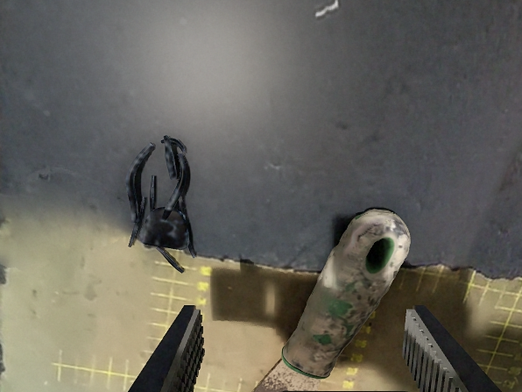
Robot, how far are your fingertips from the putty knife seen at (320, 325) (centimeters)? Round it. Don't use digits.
six centimetres
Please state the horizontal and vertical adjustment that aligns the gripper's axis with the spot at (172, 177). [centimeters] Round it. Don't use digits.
seven centimetres to the left; five centimetres up
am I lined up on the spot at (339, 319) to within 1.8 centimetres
no
